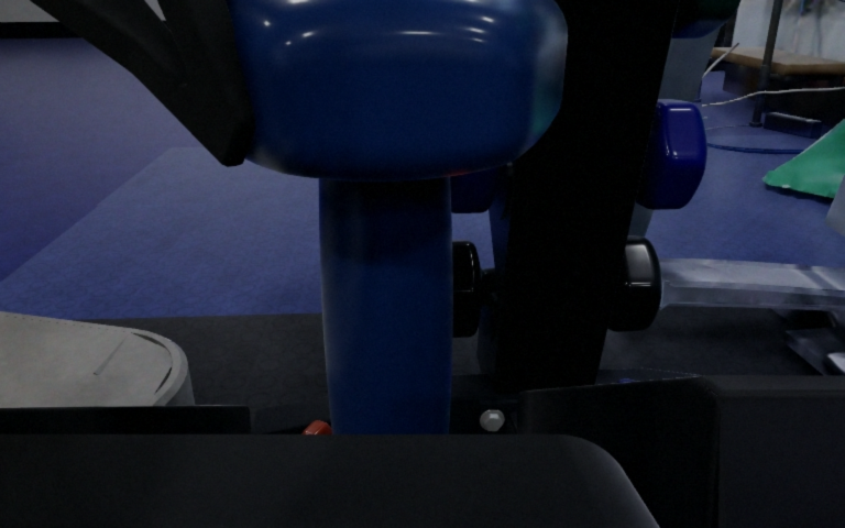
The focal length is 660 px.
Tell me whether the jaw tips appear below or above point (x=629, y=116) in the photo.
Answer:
below
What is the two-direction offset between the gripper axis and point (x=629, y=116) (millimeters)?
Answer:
153 millimeters to the right, 79 millimeters up
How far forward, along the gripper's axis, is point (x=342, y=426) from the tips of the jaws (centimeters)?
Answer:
roughly 3.5 centimeters
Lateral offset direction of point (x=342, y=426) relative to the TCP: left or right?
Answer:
left
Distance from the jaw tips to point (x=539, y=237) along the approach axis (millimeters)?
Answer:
roughly 392 millimeters
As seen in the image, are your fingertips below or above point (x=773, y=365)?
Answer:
below
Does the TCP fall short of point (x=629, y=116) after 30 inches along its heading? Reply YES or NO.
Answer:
NO
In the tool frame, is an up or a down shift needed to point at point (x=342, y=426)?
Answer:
down
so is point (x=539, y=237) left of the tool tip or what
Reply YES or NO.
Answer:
NO
